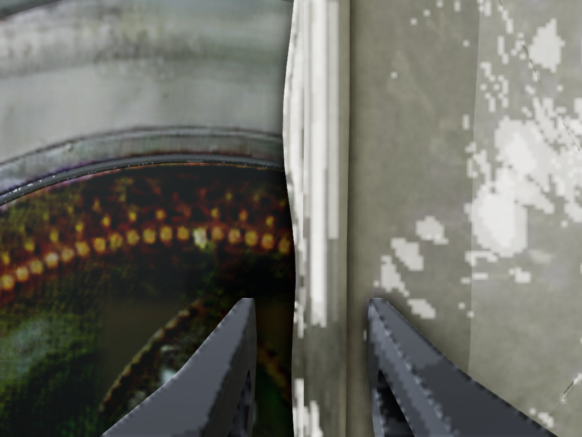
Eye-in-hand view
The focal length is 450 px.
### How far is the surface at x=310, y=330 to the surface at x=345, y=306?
about 9 mm

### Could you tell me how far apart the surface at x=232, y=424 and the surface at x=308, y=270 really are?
about 34 mm

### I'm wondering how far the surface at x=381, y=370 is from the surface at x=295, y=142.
about 50 mm

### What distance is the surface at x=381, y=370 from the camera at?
about 87 mm

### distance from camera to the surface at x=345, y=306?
about 100 mm

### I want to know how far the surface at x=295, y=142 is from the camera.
about 99 mm

